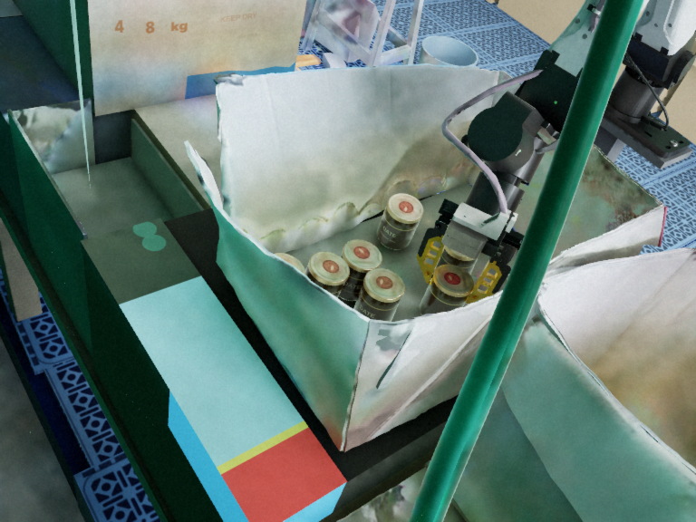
lens-to-jar located at 397,220 distance (millimetres): 840
the long green strip located at 566,178 depth estimate (millimetres): 188
the spot at pixel 575,146 range from camera (millimetres): 183
nearer the camera, the spot at pixel 399,269 or the spot at pixel 32,238: spot at pixel 399,269
front-most of the spot at pixel 310,126, the spot at pixel 81,166: spot at pixel 310,126
the spot at pixel 300,325 depth estimate (millimetres): 600
